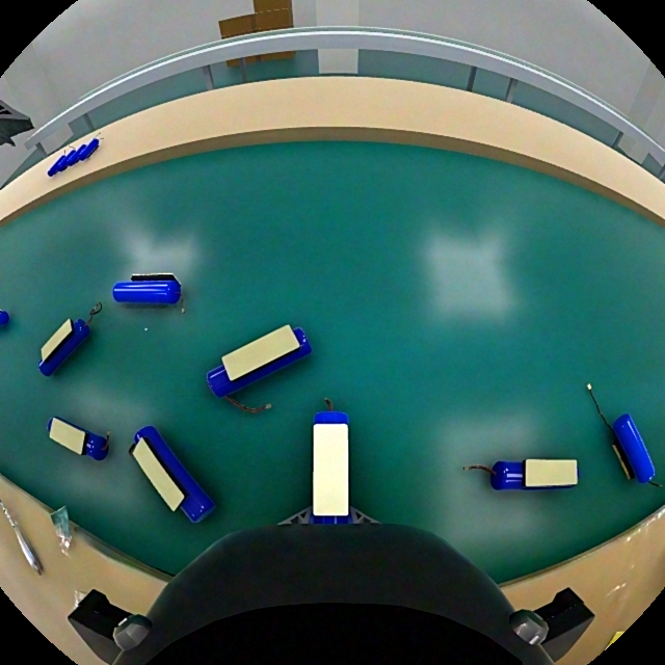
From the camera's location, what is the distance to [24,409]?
156 millimetres

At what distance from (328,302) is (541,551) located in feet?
0.751

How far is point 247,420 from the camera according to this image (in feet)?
0.530

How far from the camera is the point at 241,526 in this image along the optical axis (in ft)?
0.436

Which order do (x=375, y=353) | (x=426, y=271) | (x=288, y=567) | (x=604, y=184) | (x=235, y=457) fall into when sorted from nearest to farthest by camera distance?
(x=288, y=567) < (x=235, y=457) < (x=375, y=353) < (x=426, y=271) < (x=604, y=184)

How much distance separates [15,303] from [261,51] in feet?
5.836

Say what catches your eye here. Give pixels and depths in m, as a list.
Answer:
- blue battery [319, 420]: 0.138 m

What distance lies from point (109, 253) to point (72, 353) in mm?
114

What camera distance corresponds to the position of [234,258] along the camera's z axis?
0.217 meters

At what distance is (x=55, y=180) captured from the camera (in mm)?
326

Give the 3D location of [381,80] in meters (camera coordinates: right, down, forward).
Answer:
(0.095, -0.484, 0.400)

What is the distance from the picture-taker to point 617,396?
154 millimetres

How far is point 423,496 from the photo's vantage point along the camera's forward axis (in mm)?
140

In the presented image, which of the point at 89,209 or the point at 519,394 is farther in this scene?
the point at 89,209

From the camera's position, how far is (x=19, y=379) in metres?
0.169

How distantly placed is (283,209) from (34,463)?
1.084 feet

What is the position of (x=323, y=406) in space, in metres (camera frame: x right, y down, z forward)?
(-0.005, 0.043, 0.165)

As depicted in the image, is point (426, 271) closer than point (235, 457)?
No
